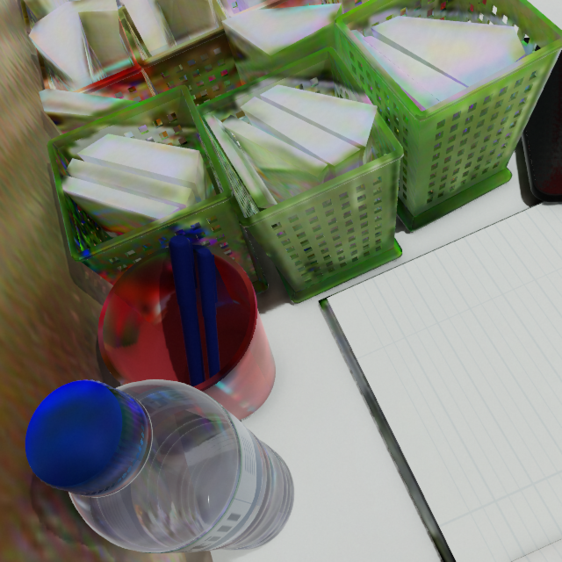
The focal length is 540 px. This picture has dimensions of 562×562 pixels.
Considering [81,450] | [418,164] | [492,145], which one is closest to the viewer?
[81,450]

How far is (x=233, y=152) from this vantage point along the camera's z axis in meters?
0.304

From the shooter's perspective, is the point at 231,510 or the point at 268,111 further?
the point at 268,111

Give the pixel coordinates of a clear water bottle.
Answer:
(249, 500)

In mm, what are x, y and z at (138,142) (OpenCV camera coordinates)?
(-85, -83, 321)

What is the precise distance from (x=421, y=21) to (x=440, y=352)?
0.206 m

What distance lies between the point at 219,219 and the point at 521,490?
23.3cm

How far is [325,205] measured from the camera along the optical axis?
0.304 meters

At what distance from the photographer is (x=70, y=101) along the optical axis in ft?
1.163

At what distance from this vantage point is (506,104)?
32.0 cm

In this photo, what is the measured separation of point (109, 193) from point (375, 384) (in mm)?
203

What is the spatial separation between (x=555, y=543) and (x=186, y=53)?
1.279 feet

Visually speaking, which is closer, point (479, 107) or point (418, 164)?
point (479, 107)

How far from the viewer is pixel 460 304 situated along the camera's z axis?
0.365 m

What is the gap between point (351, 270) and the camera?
0.387m

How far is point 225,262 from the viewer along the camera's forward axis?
0.296m

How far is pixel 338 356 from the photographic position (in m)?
0.369

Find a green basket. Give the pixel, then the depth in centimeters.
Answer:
(381,178), 30.1 centimeters

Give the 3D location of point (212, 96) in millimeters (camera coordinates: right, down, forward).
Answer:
(-55, -149, 433)
